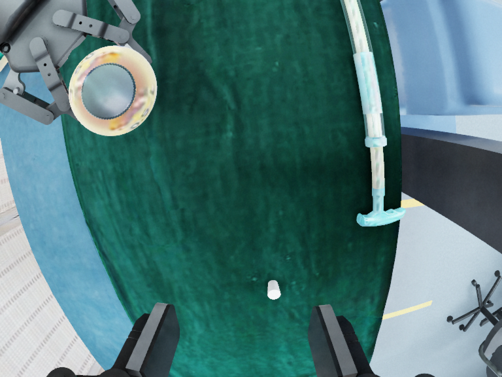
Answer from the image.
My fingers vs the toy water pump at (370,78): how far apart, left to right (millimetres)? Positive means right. 150
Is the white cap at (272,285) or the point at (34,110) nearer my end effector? point at (34,110)
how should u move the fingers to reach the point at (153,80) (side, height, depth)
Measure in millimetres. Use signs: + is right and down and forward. -61, -110, 84
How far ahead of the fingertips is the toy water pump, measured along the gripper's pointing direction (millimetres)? 210
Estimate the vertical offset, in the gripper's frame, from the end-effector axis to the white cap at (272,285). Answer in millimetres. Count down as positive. 155
